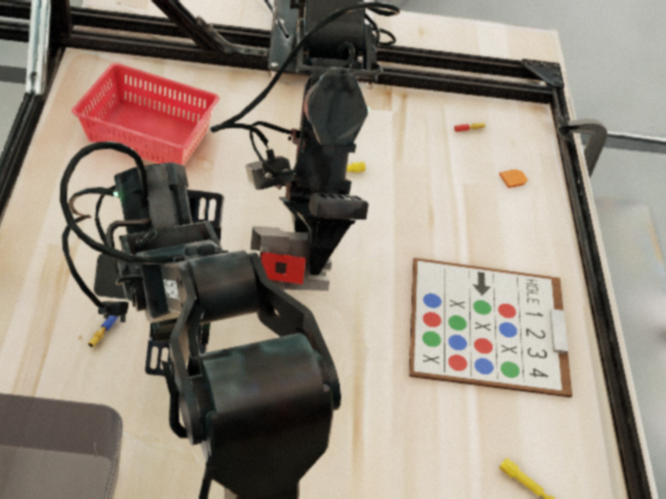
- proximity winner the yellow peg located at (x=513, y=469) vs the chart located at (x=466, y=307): yellow peg
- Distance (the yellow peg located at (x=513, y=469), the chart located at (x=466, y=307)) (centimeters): 21.4
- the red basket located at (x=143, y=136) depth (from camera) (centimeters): 112.9
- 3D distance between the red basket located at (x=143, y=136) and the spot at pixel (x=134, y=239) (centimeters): 39.7
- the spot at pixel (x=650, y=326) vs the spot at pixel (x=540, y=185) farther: spot at pixel (x=650, y=326)
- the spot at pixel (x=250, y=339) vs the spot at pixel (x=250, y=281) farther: spot at pixel (x=250, y=339)
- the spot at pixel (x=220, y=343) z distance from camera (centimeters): 100.9
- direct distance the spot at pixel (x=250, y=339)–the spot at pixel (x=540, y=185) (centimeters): 47.2
